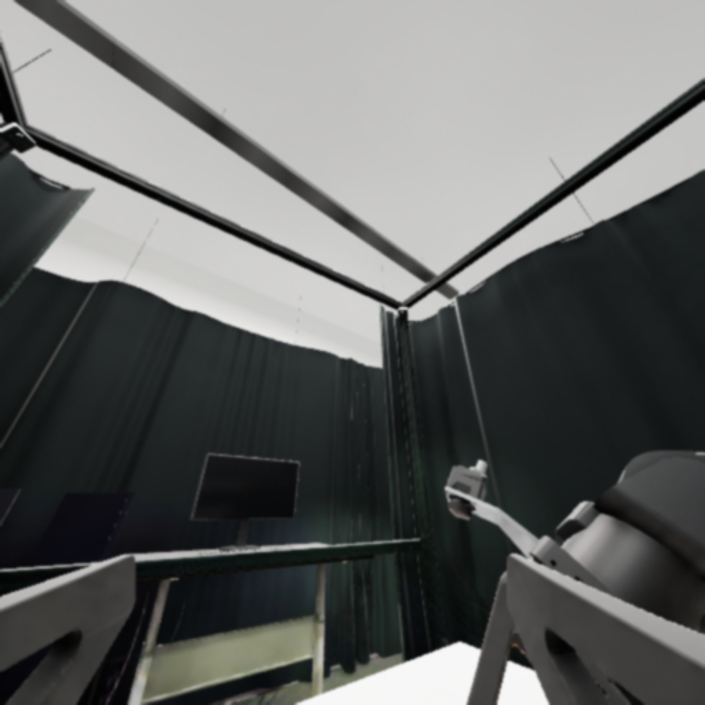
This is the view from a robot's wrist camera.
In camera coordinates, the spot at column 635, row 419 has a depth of 112 centimetres.
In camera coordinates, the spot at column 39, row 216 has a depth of 124 centimetres.
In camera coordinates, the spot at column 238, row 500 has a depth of 148 centimetres.
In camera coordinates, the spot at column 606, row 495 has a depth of 17 centimetres.
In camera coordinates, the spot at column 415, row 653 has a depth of 123 centimetres.
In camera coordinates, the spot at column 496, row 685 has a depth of 13 centimetres.
